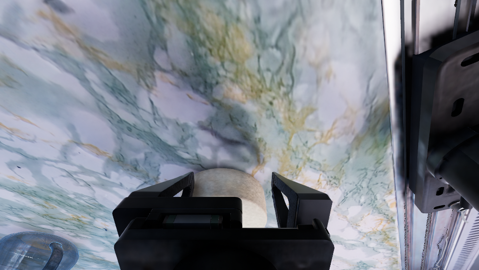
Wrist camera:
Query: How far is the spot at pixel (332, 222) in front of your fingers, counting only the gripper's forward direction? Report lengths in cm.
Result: About 5.8 centimeters.
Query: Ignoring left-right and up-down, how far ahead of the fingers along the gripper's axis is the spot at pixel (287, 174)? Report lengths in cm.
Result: About 2.1 centimeters.
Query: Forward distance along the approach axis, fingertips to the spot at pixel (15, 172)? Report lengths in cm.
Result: About 1.6 centimeters.
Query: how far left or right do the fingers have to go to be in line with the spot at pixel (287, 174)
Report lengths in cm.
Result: 6.1 centimeters right.
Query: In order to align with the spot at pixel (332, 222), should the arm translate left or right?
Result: Right.
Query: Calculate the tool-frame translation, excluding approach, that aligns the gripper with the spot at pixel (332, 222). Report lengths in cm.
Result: 14.8 centimeters right / 11.6 centimeters down.
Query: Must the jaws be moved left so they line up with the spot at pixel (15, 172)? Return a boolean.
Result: True
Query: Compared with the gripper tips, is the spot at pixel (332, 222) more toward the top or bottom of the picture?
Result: Bottom.
